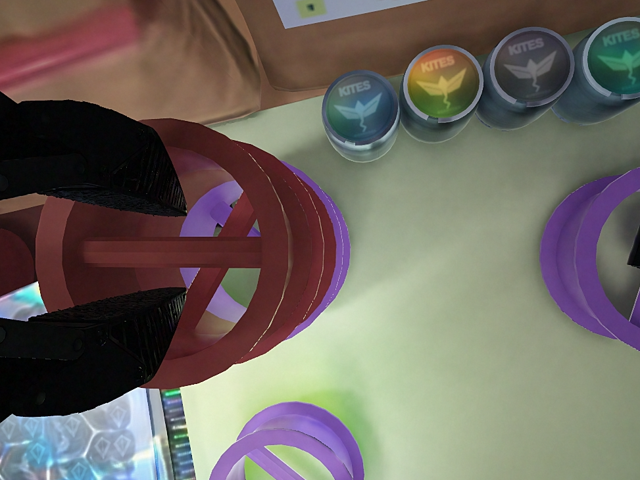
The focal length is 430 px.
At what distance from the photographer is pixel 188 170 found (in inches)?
9.40

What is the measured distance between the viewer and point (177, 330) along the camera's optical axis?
23.8 centimetres

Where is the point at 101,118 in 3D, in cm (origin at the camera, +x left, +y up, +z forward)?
(6.4, 3.6, 12.5)

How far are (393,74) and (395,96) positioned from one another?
0.084 metres

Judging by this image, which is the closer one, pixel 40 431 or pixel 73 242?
pixel 73 242

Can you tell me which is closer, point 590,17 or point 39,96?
point 39,96

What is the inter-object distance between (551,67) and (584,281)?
14.4 centimetres

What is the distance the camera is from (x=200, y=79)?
0.965 ft

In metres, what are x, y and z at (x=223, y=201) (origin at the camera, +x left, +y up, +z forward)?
(0.081, 0.033, 0.361)

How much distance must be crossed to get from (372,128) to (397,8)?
79mm

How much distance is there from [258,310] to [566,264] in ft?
0.811

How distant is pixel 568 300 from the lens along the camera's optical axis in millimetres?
329

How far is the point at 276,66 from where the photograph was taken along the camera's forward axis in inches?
13.66

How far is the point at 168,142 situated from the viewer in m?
0.187

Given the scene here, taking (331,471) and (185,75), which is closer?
(185,75)

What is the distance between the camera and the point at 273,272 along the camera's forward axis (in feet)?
0.584

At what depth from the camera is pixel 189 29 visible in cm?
24.9
